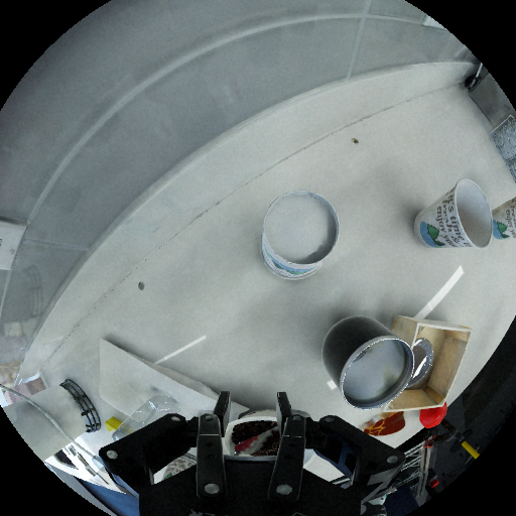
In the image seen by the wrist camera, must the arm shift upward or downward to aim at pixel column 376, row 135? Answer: Up.
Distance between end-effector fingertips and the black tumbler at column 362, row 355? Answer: 7.3 inches.
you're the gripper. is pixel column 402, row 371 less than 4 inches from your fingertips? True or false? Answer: False.
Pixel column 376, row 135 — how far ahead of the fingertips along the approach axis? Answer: 3.3 inches.
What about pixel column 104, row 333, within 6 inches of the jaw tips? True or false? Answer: False.
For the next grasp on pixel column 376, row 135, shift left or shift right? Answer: Right.
